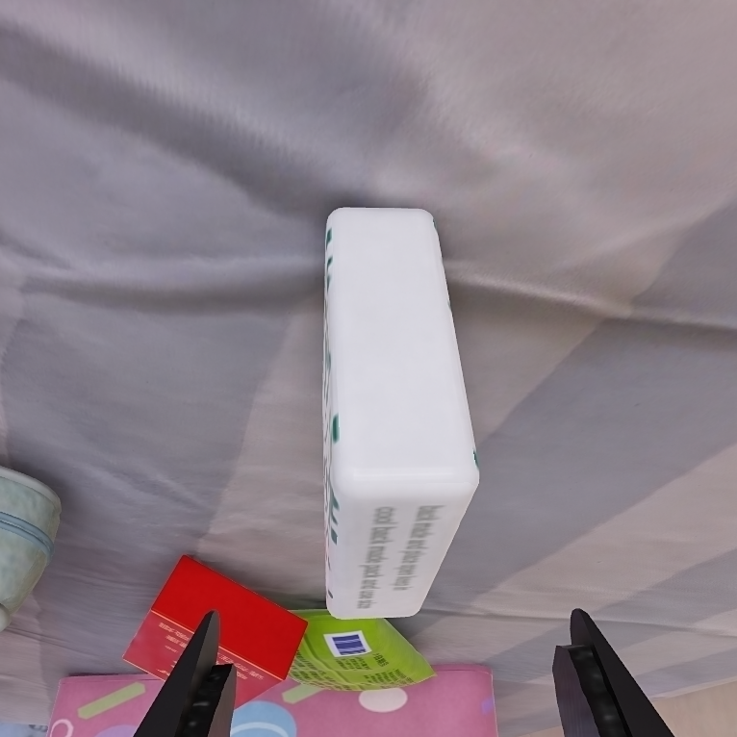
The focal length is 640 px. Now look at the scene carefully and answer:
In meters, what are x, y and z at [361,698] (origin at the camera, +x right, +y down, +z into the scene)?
(-0.004, 0.189, 0.366)

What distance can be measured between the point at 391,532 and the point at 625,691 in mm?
35

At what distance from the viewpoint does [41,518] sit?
171mm

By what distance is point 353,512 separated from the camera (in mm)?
78

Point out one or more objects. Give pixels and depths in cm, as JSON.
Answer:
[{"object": "white box", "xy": [407, 477], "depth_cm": 7.5}]

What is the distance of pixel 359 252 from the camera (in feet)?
0.313

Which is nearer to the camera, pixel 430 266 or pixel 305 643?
pixel 430 266

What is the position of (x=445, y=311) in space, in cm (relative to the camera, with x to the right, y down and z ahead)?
(1.1, -0.8, 9.0)

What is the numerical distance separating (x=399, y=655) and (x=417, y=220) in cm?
23.8

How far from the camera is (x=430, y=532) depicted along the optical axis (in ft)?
0.278

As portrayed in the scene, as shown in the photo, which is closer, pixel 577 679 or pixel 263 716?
pixel 577 679

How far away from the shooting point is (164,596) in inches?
8.57

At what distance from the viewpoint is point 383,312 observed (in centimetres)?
8.9

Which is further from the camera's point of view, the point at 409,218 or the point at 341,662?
the point at 341,662

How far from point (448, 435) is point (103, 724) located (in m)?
0.398

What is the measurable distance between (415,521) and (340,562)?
0.018 m

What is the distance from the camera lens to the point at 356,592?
10.4 cm

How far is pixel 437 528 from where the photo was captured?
84 mm
